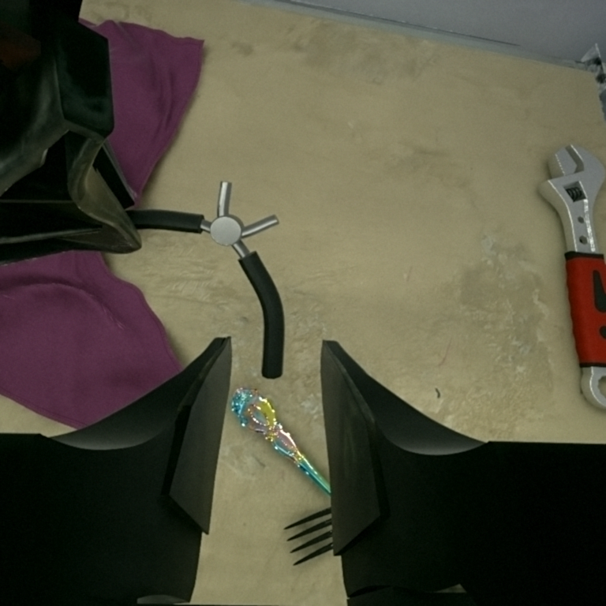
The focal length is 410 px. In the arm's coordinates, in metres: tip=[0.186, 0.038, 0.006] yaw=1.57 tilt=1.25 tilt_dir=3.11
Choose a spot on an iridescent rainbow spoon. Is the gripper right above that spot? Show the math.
Iridescent rainbow spoon: pixel (251, 402)
Going straight down, the gripper lands at: (271, 354)
Offset right in the image ≈ -0.006 m
Offset up in the image ≈ -0.009 m
Image right, in the arm's axes = (cos(yaw), sin(yaw)) = (cos(1.57), sin(1.57)) = (0.001, 1.000)
Image up, in the arm's axes = (-sin(yaw), cos(yaw)) = (-1.000, 0.001)
Move = offset right · image right + offset up · image up = -0.006 · (0.001, 1.000) + (-0.009) · (-1.000, 0.001) = (0.009, -0.006) m
New position = tip + move = (0.186, 0.038) + (0.009, -0.006) = (0.195, 0.032) m
Length of the move = √(0.009² + (-0.006)²) = 0.011 m
Lined up (within 0.02 m)? 0.011 < 0.02, so yes
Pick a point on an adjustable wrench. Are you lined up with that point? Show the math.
Adjustable wrench: pixel (574, 162)
Going straight down, the gripper lands at: (271, 354)
Offset right in the image ≈ 0.302 m
Offset up in the image ≈ 0.231 m
Image right, in the arm's axes = (cos(yaw), sin(yaw)) = (cos(1.57), sin(1.57)) = (0.001, 1.000)
Image up, in the arm's axes = (-sin(yaw), cos(yaw)) = (-1.000, 0.001)
Move = offset right · image right + offset up · image up = 0.302 · (0.001, 1.000) + 0.231 · (-1.000, 0.001) = (-0.231, 0.302) m
New position = tip + move = (0.186, 0.038) + (-0.231, 0.302) = (-0.045, 0.340) m
Length of the move = √((-0.231)² + 0.302²) = 0.380 m
Lined up (within 0.02 m)? 0.380 ≥ 0.02, so no
